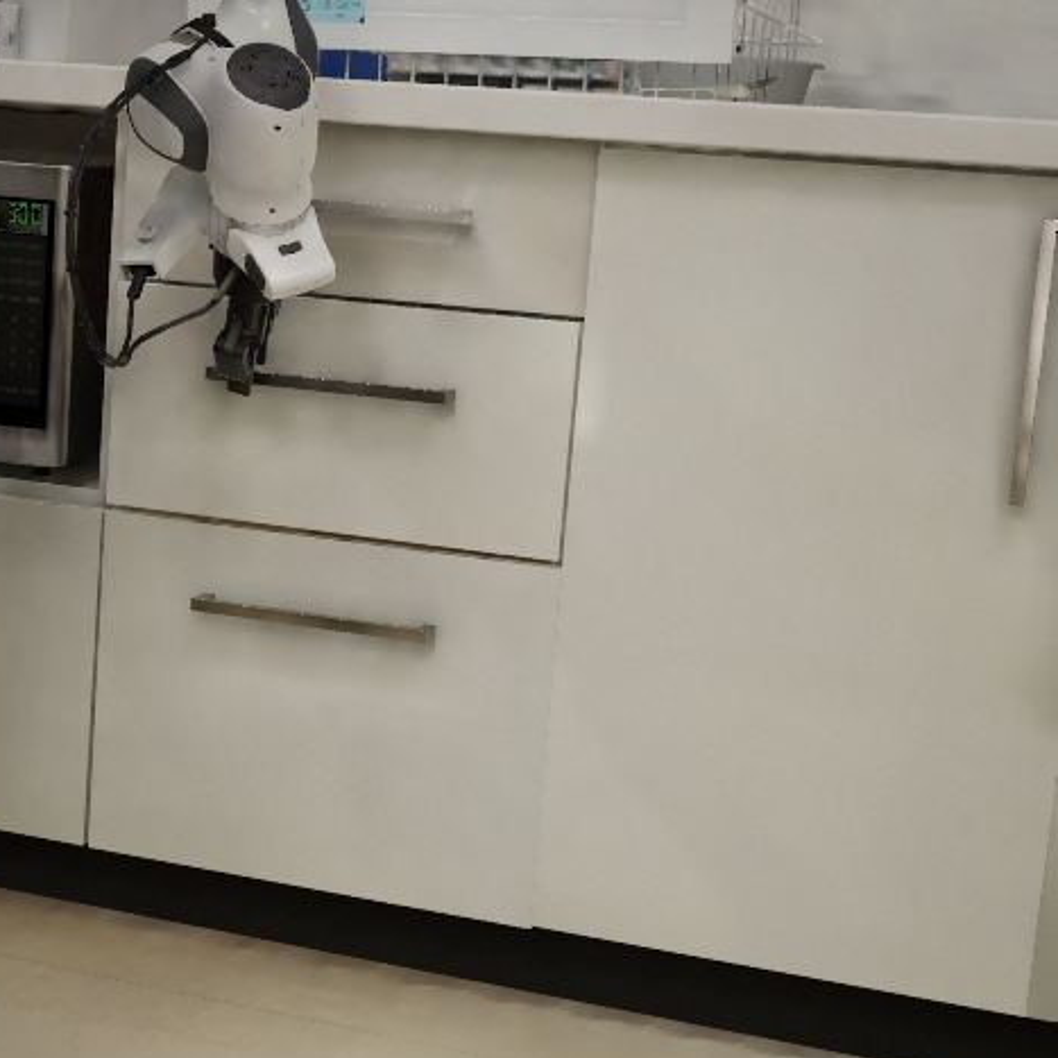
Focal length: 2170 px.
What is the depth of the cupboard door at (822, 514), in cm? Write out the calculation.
Actual size: about 71.5 cm
Edges: (782, 971), (854, 165)
Size in the image = sqrt((854 - 782)^2 + (971 - 165)^2) = 809 px
Depth = focal length * actual size / size in the image = 2170 * 71.5 / 809 = 191.8 cm
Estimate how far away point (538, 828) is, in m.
2.02
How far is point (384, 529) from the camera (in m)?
2.03
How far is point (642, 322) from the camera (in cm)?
192.0
